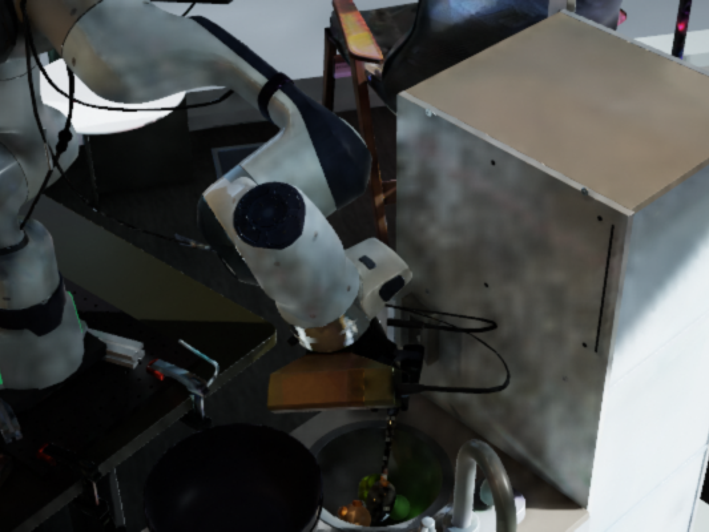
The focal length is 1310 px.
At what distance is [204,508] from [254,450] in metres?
0.076

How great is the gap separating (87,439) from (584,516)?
2.590 feet

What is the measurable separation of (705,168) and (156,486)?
0.602m

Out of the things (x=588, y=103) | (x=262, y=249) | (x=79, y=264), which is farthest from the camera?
(x=79, y=264)

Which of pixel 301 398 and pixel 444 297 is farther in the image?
pixel 444 297

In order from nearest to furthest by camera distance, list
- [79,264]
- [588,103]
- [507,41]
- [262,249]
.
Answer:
[262,249], [588,103], [507,41], [79,264]

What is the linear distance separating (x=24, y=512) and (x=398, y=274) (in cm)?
74.5

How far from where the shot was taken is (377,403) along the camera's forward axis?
4.110 ft

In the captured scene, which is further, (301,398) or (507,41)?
(507,41)

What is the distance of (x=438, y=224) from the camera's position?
1.333m

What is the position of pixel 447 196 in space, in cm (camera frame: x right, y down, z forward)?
(9.2, -6.9, 130.2)

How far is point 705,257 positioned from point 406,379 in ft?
1.103

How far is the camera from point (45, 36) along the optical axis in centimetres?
138.9

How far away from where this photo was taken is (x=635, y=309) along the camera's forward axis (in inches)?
48.82

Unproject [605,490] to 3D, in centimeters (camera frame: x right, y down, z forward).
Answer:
(26.7, 23.8, 139.5)

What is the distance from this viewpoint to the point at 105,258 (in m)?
2.195

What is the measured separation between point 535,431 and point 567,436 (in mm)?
46

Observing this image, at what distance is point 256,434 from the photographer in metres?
1.313

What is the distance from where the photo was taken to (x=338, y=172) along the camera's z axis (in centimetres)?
127.2

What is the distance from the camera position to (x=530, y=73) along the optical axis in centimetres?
131.8

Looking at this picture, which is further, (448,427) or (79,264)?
(79,264)

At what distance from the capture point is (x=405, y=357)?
4.470ft

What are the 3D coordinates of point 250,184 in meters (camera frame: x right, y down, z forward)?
(-0.098, -0.078, 1.247)
